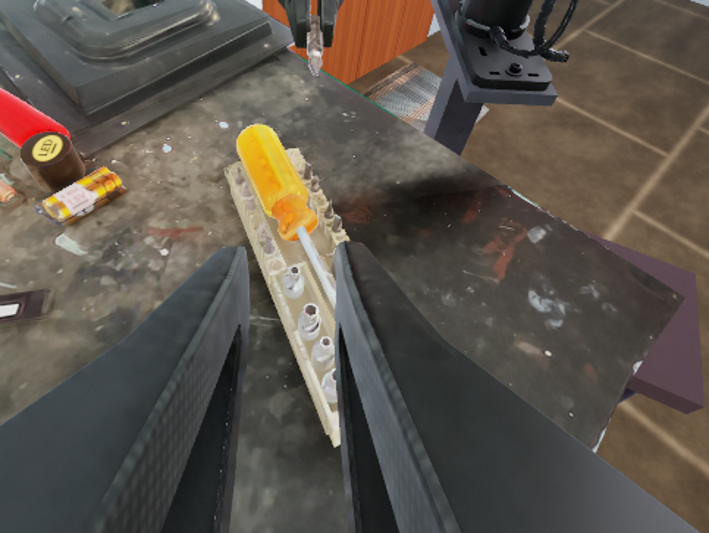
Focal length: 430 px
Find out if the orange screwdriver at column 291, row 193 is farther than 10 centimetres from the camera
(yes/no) yes
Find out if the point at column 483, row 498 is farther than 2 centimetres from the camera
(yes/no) yes
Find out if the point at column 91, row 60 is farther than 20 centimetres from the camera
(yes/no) yes
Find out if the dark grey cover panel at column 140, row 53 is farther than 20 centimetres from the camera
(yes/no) yes
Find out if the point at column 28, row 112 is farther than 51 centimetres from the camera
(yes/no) no
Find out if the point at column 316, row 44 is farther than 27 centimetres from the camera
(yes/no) no
